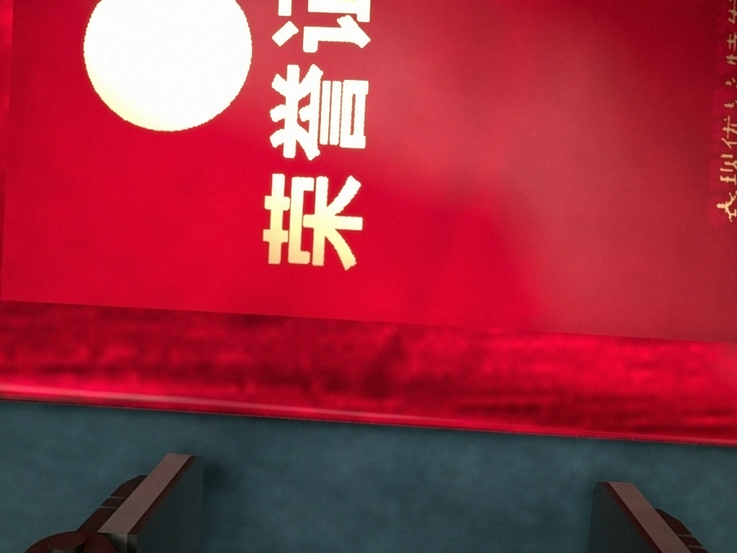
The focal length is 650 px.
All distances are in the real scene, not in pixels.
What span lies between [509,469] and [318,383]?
0.05 metres

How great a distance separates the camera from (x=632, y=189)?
14.0 centimetres

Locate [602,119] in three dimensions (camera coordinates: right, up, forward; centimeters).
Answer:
(5.0, 3.4, 14.0)

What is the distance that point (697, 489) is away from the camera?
0.15m

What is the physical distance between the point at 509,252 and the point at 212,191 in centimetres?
6.6

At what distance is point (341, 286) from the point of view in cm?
14.1

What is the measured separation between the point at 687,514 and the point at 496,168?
0.09 metres

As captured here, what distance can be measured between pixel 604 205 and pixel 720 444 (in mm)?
59

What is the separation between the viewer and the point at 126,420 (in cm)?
15.3

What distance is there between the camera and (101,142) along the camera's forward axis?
14.1cm

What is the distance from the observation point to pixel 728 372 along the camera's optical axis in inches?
5.58

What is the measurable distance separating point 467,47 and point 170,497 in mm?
109

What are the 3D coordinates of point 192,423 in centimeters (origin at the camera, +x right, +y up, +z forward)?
(-4.1, -3.4, 15.3)

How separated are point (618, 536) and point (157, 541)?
8.6 cm

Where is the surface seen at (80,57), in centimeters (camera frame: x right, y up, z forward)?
(-6.2, 4.7, 14.1)

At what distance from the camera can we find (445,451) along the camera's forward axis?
5.98 inches

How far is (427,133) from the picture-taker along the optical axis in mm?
140

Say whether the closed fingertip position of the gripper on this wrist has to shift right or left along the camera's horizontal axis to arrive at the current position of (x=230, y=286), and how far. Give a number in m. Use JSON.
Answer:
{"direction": "left", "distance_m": 0.036}

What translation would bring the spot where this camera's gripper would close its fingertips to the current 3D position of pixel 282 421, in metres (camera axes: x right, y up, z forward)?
(-0.026, 0.016, 0.004)

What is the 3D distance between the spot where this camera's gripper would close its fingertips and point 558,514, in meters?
0.04

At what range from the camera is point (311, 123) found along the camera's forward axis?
5.51 inches
